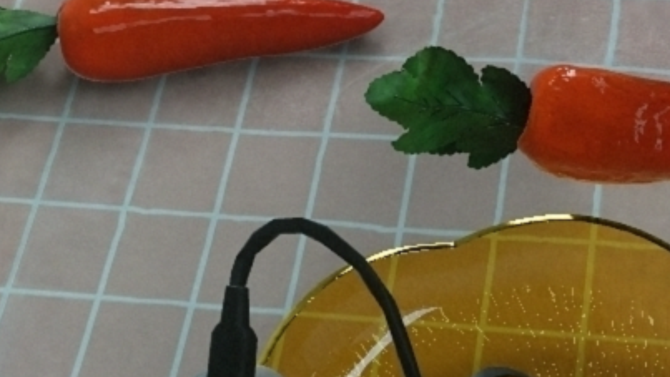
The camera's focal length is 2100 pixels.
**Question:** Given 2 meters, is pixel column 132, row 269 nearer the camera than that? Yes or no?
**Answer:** yes

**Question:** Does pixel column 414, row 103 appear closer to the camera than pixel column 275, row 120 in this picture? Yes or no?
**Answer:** yes

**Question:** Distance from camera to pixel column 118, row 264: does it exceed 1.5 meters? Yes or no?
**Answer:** no

